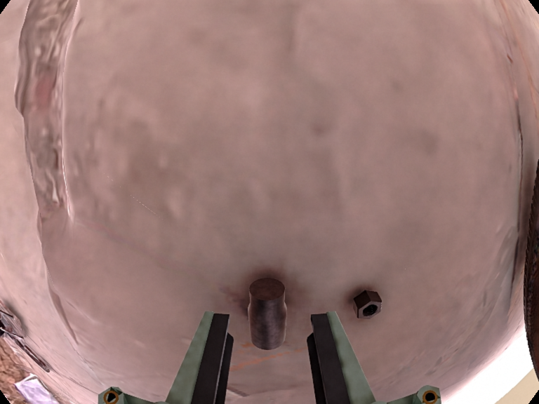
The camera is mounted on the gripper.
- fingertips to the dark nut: 5 centimetres
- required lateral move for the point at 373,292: right
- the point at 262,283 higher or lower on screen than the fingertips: higher
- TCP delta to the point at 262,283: left by 0 centimetres / up by 2 centimetres / forward by 1 centimetre
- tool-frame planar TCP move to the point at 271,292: right by 0 centimetres / up by 2 centimetres
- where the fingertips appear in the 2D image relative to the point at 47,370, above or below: above
